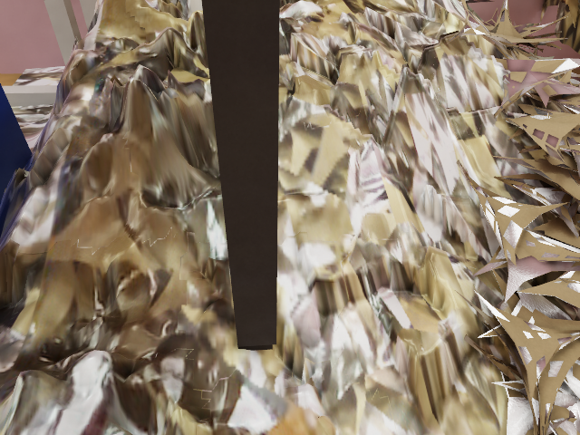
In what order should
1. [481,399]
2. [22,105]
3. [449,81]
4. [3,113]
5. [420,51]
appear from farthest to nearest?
[22,105]
[3,113]
[420,51]
[449,81]
[481,399]

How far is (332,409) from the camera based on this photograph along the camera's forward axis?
24.22 inches

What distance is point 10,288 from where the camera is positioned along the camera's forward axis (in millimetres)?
700

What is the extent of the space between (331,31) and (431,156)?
0.330m

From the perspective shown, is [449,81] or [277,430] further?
[449,81]

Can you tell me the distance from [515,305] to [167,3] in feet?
2.969

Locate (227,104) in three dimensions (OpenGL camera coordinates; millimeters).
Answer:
(-53, 95, -365)

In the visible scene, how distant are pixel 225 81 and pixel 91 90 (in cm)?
55.4

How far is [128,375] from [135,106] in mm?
401

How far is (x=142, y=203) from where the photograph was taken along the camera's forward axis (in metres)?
0.696

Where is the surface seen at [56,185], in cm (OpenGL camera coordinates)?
(-38.6, 5.3, -71.8)

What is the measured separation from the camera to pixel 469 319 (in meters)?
0.667

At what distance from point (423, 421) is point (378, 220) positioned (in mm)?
314

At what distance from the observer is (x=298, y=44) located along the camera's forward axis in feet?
2.684

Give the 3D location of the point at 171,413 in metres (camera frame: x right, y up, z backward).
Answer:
(-0.150, -0.250, -0.552)

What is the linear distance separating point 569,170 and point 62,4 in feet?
4.198

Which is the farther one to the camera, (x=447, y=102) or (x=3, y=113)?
(x=3, y=113)

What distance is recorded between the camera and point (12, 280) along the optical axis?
0.693 metres

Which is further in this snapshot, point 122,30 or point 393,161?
point 122,30

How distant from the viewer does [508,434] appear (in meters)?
0.578

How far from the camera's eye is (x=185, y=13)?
3.194 ft

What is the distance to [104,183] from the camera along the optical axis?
723mm

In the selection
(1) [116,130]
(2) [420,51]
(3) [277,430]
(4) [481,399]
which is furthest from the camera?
(2) [420,51]
